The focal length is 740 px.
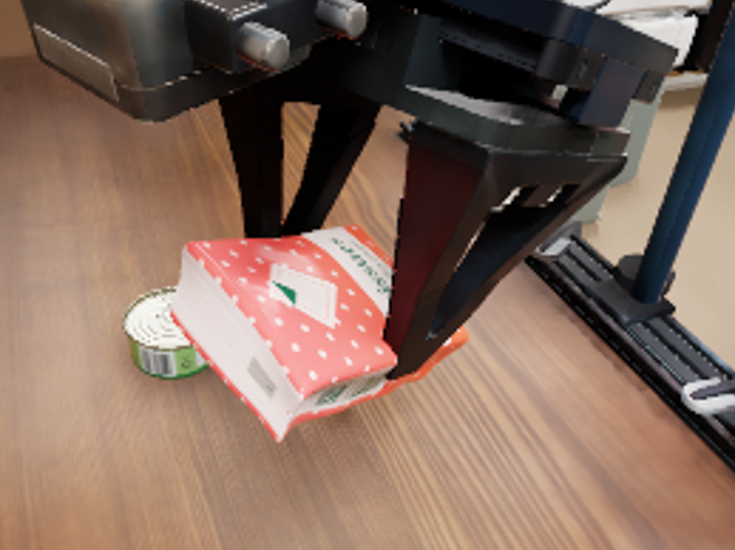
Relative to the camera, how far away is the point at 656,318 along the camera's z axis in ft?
2.086

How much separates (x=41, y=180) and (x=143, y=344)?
0.356 metres

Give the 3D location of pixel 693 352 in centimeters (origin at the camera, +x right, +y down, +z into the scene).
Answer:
(25.8, 6.3, 60.3)

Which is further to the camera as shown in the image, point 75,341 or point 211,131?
point 211,131

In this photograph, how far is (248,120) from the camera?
0.640 feet

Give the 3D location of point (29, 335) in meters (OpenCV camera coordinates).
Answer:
(-0.281, 0.051, 0.592)

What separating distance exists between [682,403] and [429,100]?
0.485 m

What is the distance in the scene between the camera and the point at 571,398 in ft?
1.902

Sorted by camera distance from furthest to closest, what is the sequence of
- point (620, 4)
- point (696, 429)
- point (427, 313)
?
point (620, 4) → point (696, 429) → point (427, 313)

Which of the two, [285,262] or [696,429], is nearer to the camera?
[285,262]

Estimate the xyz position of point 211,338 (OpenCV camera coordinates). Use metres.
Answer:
(-0.041, 0.017, 0.190)

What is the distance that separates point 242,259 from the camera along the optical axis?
0.645 ft

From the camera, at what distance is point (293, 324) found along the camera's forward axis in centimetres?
18.1

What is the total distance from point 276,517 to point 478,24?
1.271 ft

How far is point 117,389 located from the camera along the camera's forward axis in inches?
21.68

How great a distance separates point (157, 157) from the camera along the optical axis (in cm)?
85.5

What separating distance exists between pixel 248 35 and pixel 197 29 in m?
0.011

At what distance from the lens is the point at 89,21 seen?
12.0cm

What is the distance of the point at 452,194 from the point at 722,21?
2.466 ft

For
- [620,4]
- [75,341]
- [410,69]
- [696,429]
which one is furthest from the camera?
[620,4]

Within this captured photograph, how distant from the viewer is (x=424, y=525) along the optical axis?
474mm

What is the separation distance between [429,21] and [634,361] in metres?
0.514
